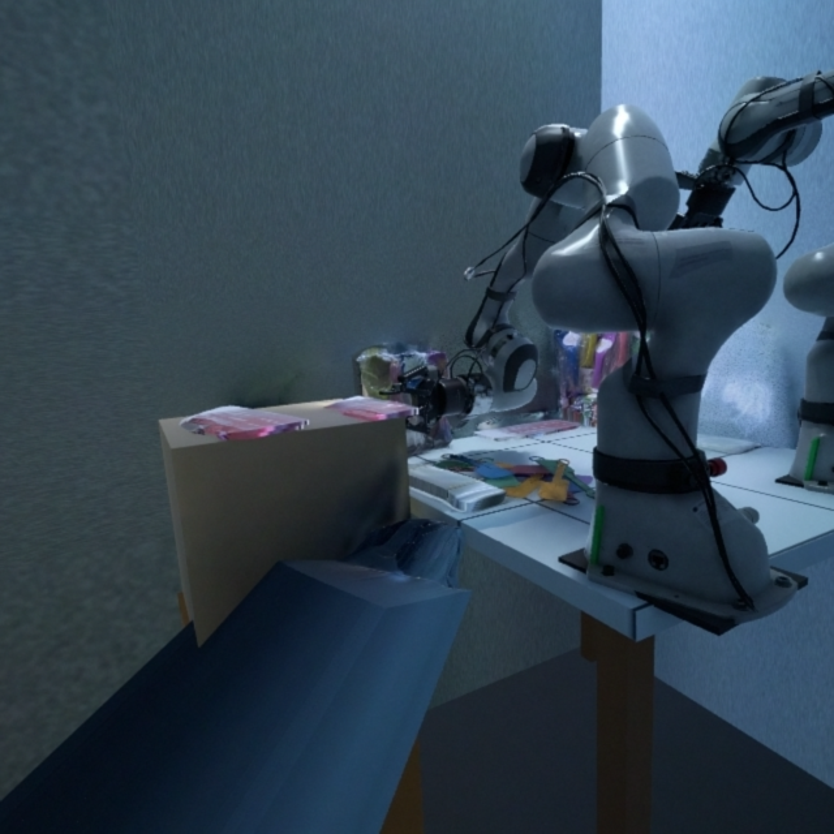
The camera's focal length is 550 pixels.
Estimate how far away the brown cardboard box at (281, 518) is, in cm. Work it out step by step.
True size ≈ 36.6 cm
Endpoints: (174, 534), (410, 500)
Size in the image = sqrt((410 - 174)^2 + (534 - 500)^2) = 238 px
Distance from the camera = focal length * true size / size in the image = 550 * 36.6 / 238 = 84.6 cm
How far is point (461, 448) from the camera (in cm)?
133.3
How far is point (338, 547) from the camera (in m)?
0.887
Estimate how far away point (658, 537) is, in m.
0.589
